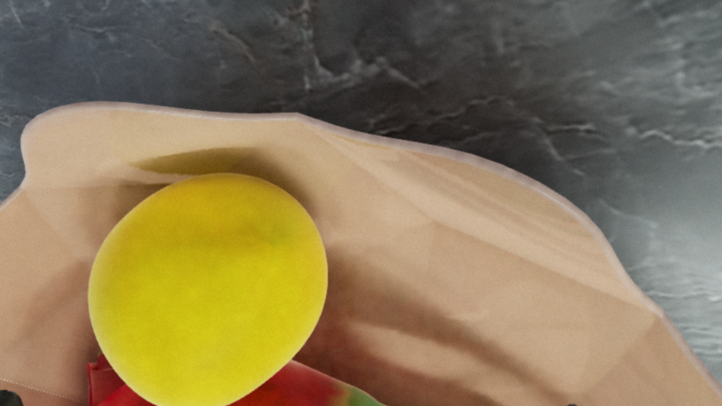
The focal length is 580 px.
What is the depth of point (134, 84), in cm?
20.3
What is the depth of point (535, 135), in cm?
16.8
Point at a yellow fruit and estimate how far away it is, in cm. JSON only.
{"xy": [210, 331], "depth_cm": 12.9}
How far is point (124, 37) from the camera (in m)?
0.197
